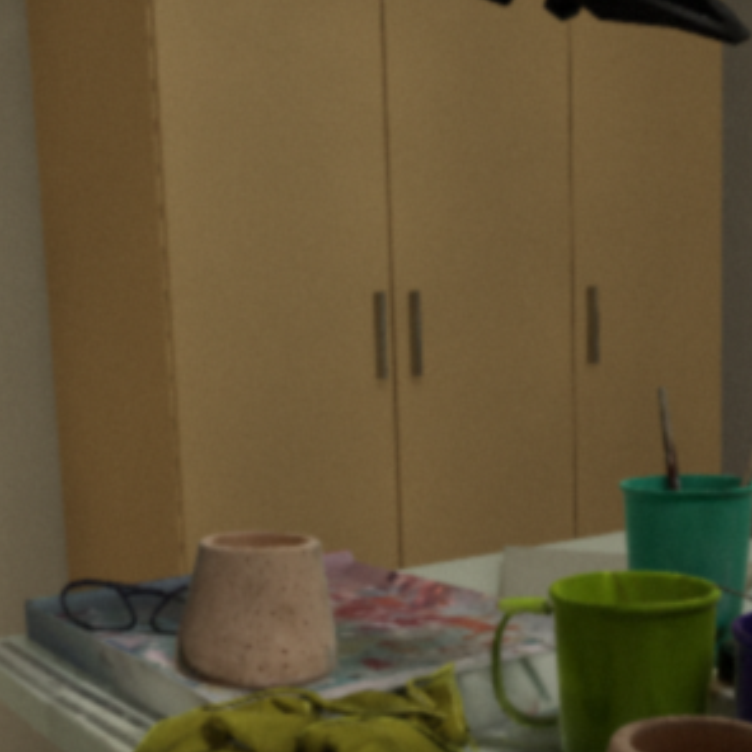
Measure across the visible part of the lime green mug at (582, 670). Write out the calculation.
True size ≈ 11.6 cm
Edges: (492, 670), (713, 670)
Size in the image = 713 − 492 = 221 px
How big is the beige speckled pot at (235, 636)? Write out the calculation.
True size ≈ 9.8 cm
Edges: (182, 609), (332, 609)
Size in the image = 332 − 182 = 150 px
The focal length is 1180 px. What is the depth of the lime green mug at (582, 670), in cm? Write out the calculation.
Distance from the camera = focal length × true size ÷ size in the image = 1180 × 11.6 ÷ 221 = 61.9 cm
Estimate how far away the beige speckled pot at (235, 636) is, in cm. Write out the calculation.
Distance from the camera = focal length × true size ÷ size in the image = 1180 × 9.8 ÷ 150 = 77.1 cm
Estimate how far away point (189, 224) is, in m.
1.724
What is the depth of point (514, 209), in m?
2.030
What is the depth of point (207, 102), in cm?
172.0
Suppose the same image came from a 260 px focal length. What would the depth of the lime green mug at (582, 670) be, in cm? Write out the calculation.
Distance from the camera = focal length × true size ÷ size in the image = 260 × 11.6 ÷ 221 = 13.6 cm
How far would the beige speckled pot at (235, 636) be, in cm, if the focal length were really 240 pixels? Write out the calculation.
Distance from the camera = focal length × true size ÷ size in the image = 240 × 9.8 ÷ 150 = 15.7 cm
